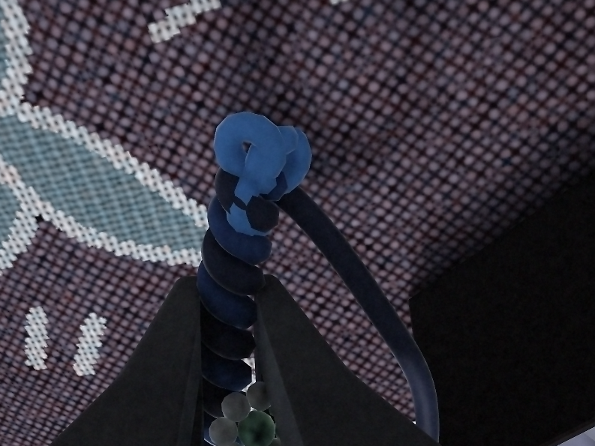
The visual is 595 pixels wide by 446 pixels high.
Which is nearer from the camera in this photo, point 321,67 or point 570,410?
point 570,410

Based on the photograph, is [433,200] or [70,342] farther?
[70,342]

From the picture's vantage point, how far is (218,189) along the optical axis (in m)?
0.103

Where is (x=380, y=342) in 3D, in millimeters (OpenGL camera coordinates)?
(23, -34, -227)

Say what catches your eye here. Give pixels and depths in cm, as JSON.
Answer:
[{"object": "blue twisted cord", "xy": [261, 173], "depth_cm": 10.1}]

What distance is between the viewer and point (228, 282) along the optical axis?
4.15 inches

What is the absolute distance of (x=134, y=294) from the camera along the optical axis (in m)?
0.217

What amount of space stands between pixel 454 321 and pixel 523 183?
37 mm

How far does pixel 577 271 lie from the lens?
0.174 meters

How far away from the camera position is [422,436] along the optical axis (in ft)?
0.237

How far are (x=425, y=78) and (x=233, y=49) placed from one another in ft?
0.140

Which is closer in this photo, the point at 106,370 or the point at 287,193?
the point at 287,193

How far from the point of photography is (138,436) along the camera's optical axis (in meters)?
0.071

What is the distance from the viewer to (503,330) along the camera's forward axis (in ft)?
0.591

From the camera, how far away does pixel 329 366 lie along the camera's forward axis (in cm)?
8.6

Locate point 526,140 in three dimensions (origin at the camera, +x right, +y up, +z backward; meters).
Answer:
(0.053, 0.019, -0.185)

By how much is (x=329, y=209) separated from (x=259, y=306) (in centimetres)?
9.5
